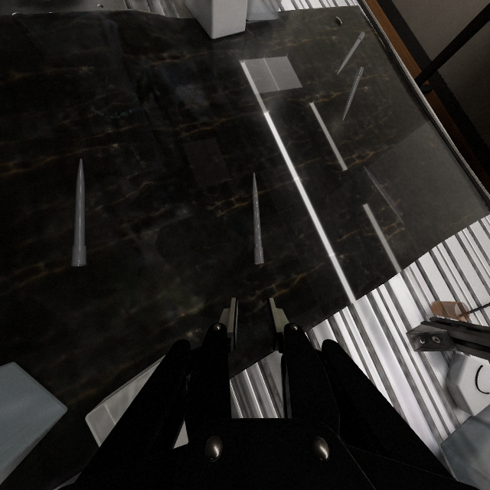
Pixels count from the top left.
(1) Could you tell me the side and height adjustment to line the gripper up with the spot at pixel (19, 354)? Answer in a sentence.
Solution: To line the gripper up with the spot at pixel (19, 354), it should move 10.1 inches left and 2.9 inches down.
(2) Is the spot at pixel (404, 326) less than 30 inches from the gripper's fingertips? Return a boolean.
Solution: True
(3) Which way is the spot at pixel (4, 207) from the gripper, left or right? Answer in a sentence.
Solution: Compared with the jaws, the spot at pixel (4, 207) is off to the left.
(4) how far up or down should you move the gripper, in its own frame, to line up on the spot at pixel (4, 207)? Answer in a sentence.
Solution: In the gripper's frame, the spot at pixel (4, 207) sits relative to its pointing line, up or down, at 3.0 inches up.
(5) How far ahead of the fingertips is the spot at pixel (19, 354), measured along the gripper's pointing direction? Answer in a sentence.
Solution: Along where the gripper points, the separation between its tips and the spot at pixel (19, 354) is 0.6 inches.
